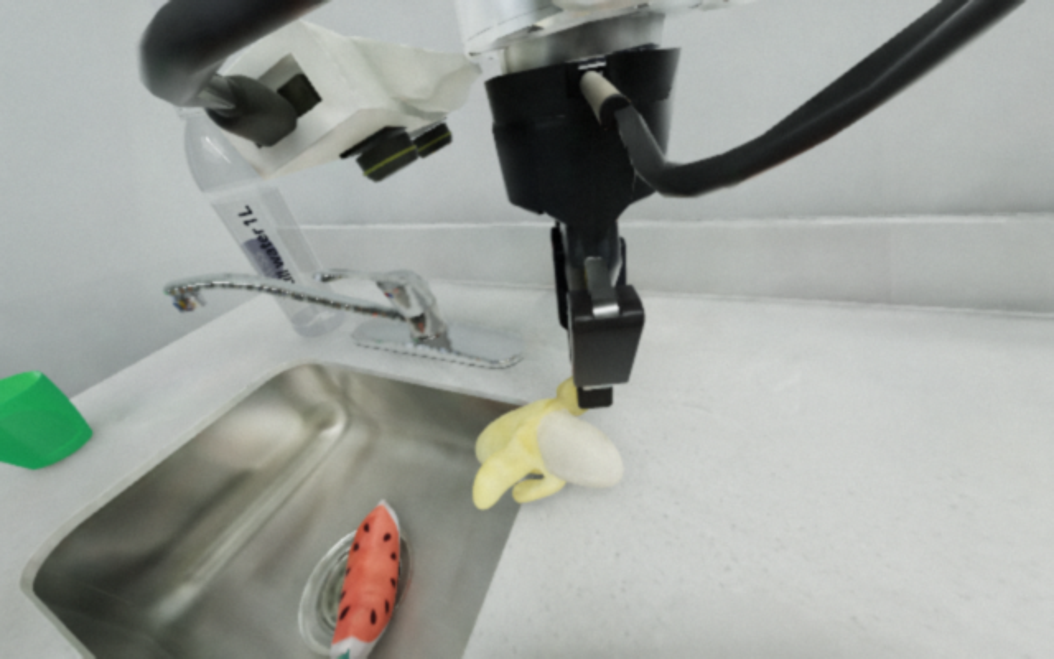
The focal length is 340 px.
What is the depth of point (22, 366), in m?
0.62
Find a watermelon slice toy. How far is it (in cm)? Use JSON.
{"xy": [366, 560], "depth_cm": 33.7}
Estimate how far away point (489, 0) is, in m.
0.10
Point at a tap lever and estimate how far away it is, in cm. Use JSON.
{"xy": [404, 285], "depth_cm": 34.9}
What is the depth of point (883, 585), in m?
0.18
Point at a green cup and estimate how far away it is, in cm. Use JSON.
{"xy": [50, 419], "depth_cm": 34.2}
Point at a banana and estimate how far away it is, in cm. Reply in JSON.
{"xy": [575, 452], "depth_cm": 21.3}
